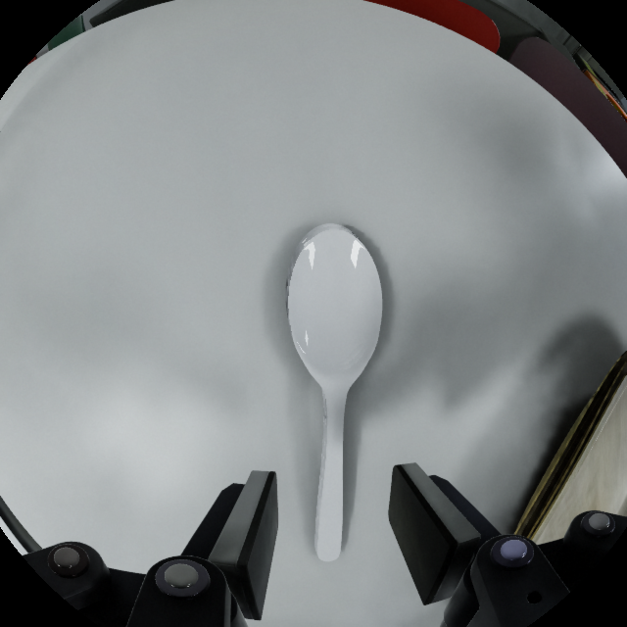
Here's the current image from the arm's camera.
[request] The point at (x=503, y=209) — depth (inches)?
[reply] 4.5 in.
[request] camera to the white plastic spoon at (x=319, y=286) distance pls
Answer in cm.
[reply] 10.8 cm.
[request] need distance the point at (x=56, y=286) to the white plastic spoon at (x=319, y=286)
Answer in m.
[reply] 0.168 m.
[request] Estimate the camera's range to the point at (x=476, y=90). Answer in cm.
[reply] 12.3 cm.
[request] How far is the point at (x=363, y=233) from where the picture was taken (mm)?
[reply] 112 mm.
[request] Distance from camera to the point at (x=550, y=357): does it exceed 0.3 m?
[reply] No.
